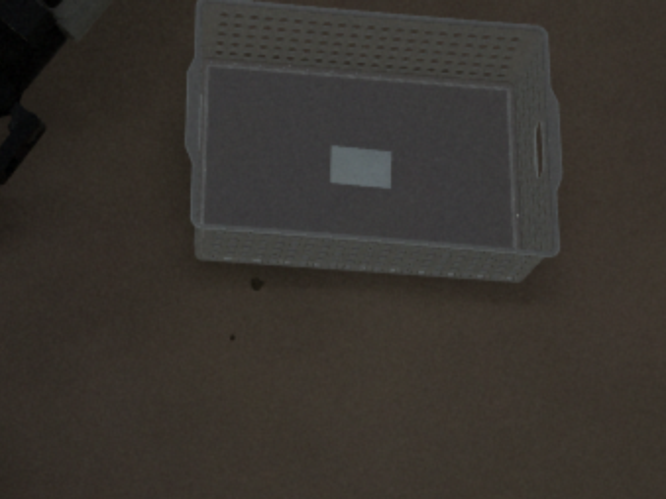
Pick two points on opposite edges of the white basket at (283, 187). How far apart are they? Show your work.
Actual span ≈ 29.9 cm
Opposite edges: (185, 127), (561, 154)
Apparent span = sqrt((561 - 185)^2 + (154 - 127)^2) = 377 px
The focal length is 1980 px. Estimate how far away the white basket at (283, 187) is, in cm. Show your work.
Depth = focal length * actual span / apparent span = 1980 * 29.9 / 377 = 157.0 cm
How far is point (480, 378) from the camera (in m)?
1.558
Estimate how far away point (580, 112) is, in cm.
167.4
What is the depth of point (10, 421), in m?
1.495
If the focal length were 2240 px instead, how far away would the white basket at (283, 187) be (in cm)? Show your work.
Depth = focal length * actual span / apparent span = 2240 * 29.9 / 377 = 177.7 cm
